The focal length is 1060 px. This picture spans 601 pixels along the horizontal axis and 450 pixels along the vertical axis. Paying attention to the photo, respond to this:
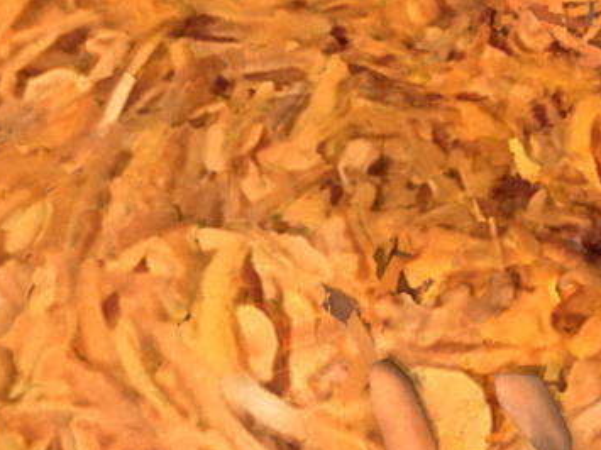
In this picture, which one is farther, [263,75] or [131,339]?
[263,75]

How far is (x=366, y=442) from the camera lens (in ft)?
1.49

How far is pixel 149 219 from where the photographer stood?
1.671 feet

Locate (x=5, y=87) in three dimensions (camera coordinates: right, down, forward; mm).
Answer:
(-170, -80, 619)

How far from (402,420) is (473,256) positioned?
3.31 inches

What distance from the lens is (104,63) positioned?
63.4 cm

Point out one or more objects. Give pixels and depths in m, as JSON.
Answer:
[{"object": "carrot offcut", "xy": [415, 430], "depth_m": 0.441}]

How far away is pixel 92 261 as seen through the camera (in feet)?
1.64

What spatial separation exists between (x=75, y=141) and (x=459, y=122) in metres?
0.22

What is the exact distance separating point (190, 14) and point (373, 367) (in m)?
0.33

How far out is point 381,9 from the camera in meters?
0.69

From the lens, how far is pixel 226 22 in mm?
683

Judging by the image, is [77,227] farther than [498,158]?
No

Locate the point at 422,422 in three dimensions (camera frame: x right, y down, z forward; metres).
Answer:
(0.051, 0.082, 0.441)

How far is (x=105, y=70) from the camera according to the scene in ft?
2.05

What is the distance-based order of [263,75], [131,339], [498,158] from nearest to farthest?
[131,339] → [498,158] → [263,75]

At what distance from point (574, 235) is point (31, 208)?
276mm

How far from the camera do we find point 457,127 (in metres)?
0.60
